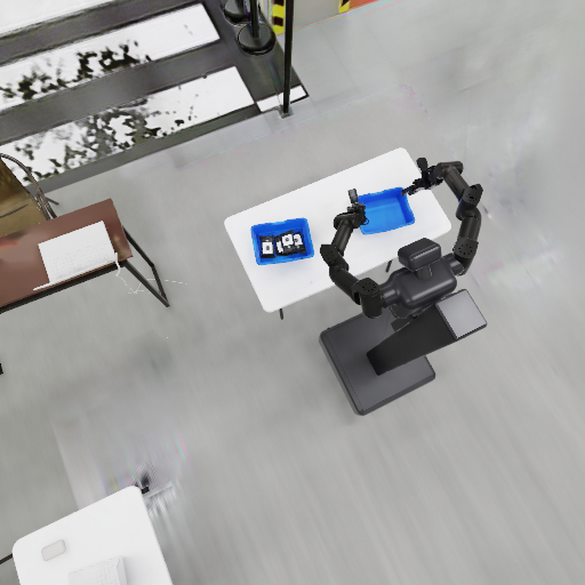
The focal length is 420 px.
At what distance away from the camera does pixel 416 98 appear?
3.584 meters

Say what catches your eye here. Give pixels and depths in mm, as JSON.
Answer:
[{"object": "desk", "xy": [23, 250], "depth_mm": 2046}, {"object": "white table", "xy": [110, 520], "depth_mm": 1949}, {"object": "blue bin", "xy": [270, 230], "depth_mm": 2344}]

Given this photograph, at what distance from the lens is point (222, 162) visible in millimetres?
3319

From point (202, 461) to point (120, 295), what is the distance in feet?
4.200

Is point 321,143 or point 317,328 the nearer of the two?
point 317,328

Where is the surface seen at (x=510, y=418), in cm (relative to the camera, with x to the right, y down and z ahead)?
(150.7, 87.4, 290.2)

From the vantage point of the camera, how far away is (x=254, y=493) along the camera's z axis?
2690 millimetres

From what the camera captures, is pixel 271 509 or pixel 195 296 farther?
pixel 195 296

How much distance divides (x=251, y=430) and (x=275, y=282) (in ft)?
3.633

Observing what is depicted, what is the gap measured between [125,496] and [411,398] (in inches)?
73.91

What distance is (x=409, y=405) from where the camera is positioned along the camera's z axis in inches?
113.82

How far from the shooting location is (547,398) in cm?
295.5

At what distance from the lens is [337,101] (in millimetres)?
3535

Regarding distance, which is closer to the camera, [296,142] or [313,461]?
[313,461]

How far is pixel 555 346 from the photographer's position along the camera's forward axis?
120.44 inches

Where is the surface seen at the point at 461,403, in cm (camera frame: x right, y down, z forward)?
(117.0, 77.4, 291.2)

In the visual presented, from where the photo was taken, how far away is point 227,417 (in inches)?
110.43

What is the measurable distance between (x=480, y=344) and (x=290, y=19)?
252.6 cm
